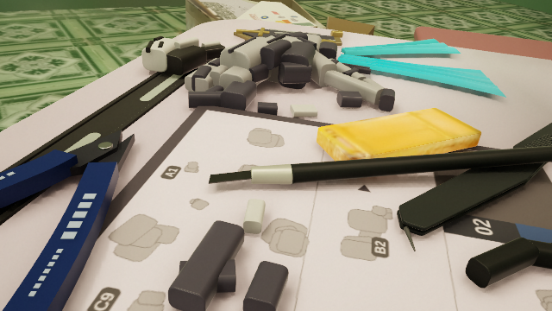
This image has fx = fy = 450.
**Question:** Estimate how far the blue handled nippers at 103,152 lies from the black hobby knife at 398,166 in the physical scene. Report lengths in meters.
**Answer:** Roughly 0.132 m.

**Question:** If I drew a straight line from the black tweezers at 478,184 to point 408,279, how long would it be (meters)?
**Answer:** Roughly 0.071 m.

**Question:** What's the as-the-crow-flies distance from point 317,247 to point 117,178 (meters)?
**Answer:** Roughly 0.090 m.

**Question:** Please give distance of point 341,171 from point 182,158. Report lengths in meters.
**Answer:** Roughly 0.074 m.

**Question:** Nearer to camera: point 317,247, or point 166,175?
**Answer:** Point 317,247.

**Question:** What is the distance between point 189,239 and point 166,175, measured point to point (meters)?
**Answer:** Roughly 0.044 m.

**Question:** Find the distance between the black tweezers at 478,184 and the camera. Report lengths in meters.
**Answer:** Roughly 0.199 m.

